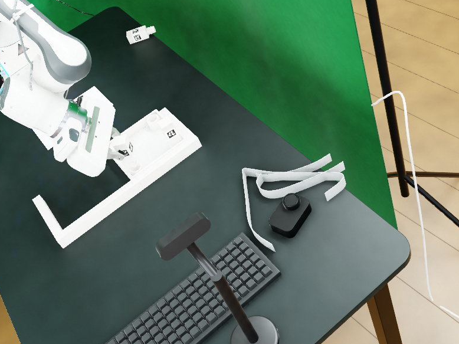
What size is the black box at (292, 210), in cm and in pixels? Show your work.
Physical span: about 9.0 cm
Edges: (278, 233), (302, 197)
Apparent span = sqrt((302 - 278)^2 + (233 - 197)^2) = 43 px
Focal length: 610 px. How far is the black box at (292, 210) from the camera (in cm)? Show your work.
Distance from the camera = focal length * physical span / apparent span = 610 * 9.0 / 43 = 127.7 cm
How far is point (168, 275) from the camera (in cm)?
124.6
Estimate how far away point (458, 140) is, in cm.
222.2
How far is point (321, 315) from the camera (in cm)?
109.6
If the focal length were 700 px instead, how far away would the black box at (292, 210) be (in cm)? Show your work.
Distance from the camera = focal length * physical span / apparent span = 700 * 9.0 / 43 = 146.5 cm
